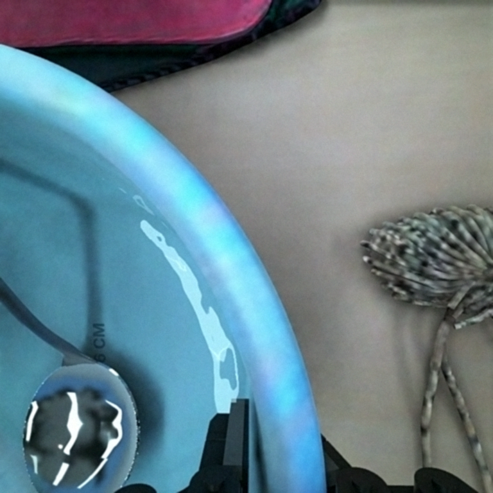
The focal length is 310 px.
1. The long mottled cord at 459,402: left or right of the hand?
Right
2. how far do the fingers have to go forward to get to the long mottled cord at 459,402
85 mm
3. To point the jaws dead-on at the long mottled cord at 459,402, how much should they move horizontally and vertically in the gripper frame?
Right: 131 mm and down: 34 mm
